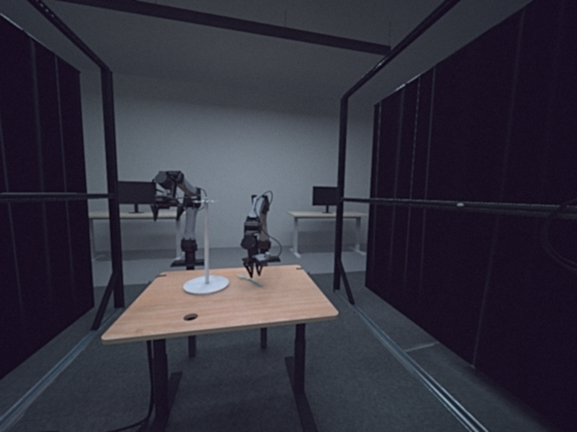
Q1. Is pixel (32, 345) at a shallower depth than the white hook stand at (199, 287)? Return a boolean.
A1. False

Q2. Tell me the distance from the viewpoint to pixel (443, 335).
A2. The distance between the lens and pixel (443, 335) is 161 centimetres.

Q3. Camera-to-pixel (151, 298) range?
A3. The distance between the lens and pixel (151, 298) is 95 centimetres.

Q4. Please give distance of the white hook stand at (199, 287) from pixel (387, 325).
A4. The segment joining the white hook stand at (199, 287) and pixel (387, 325) has a length of 157 centimetres.

Q5. If I'm looking through this camera, how far away is pixel (32, 191)?
A5. From where the picture was taken, pixel (32, 191) is about 145 centimetres away.

Q6. Not the pixel distance, the real one: how far is pixel (32, 191) from pixel (151, 298)?
A6. distance from pixel (32, 191) to pixel (151, 298) is roughly 129 centimetres

Q7. Which is closest to the camera between pixel (387, 325) and pixel (121, 419)?
A7. Of the two, pixel (387, 325) and pixel (121, 419), the one nearest the camera is pixel (121, 419).

Q8. Between pixel (32, 345) and pixel (519, 421), how far is it?
A8. Pixel (519, 421) and pixel (32, 345) are 277 centimetres apart.

